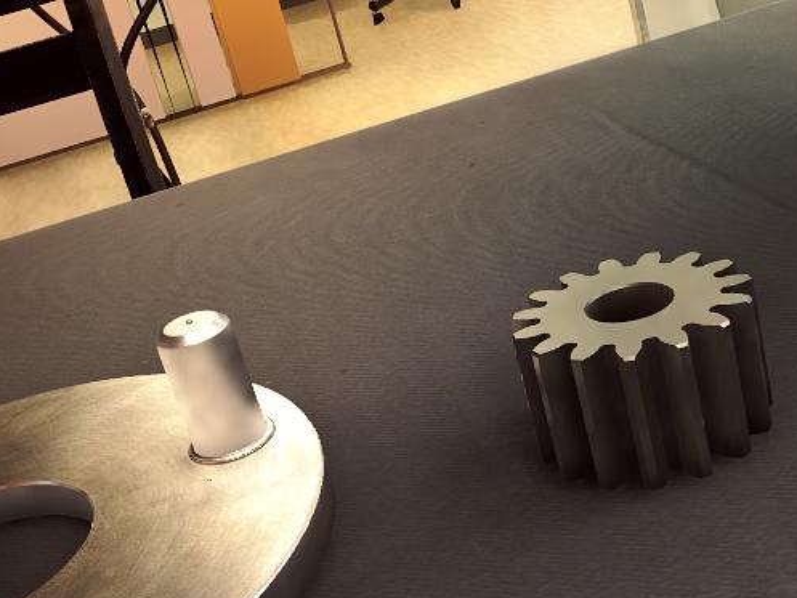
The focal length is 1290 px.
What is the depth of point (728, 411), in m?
0.212
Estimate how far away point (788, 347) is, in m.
0.247
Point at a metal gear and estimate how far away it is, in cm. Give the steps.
Location: (656, 347)
Endpoints: (525, 392), (764, 352)
Size in the image = sqrt((764 - 525)^2 + (392 - 352)^2) = 242 px
True size ≈ 4.1 cm
Depth = focal length * true size / size in the image = 1290 * 4.1 / 242 = 21.9 cm
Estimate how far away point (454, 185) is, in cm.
38.9
